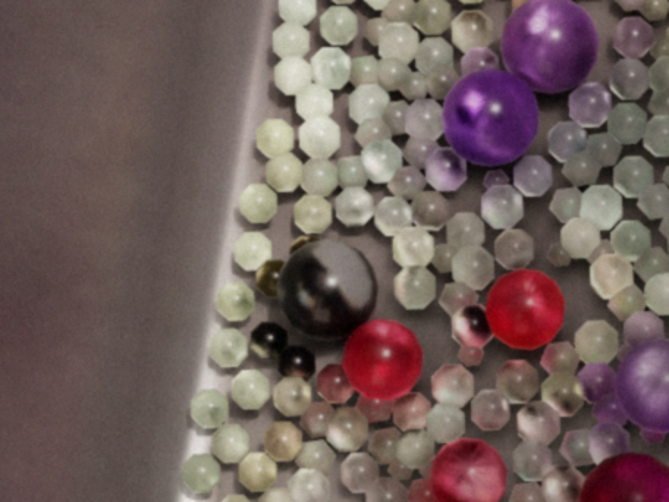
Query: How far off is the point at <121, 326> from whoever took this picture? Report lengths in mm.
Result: 309 mm
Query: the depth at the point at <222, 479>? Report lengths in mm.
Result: 314 mm
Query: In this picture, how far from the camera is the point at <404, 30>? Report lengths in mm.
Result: 321 mm
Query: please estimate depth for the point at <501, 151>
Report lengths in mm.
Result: 314 mm
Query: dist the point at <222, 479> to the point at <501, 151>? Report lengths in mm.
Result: 41 mm
